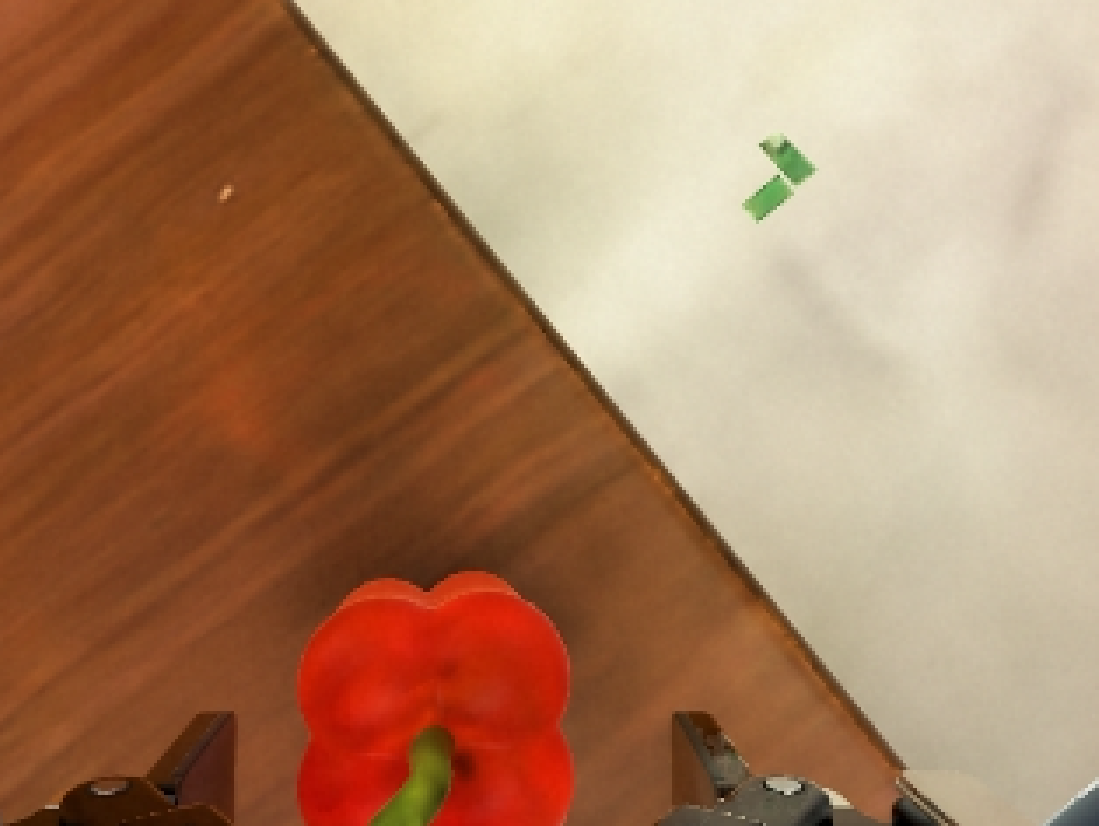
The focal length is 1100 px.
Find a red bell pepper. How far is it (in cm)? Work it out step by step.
Pixel: (414, 768)
Edges: (301, 708), (566, 708)
Span in pixels = 566 − 301 = 265 px
Real span ≈ 4.2 cm
Depth = focal length × real span / span in pixels = 1100 × 4.2 / 265 = 17.4 cm
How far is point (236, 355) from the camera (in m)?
0.23
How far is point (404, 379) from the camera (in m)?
0.23
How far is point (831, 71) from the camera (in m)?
1.01
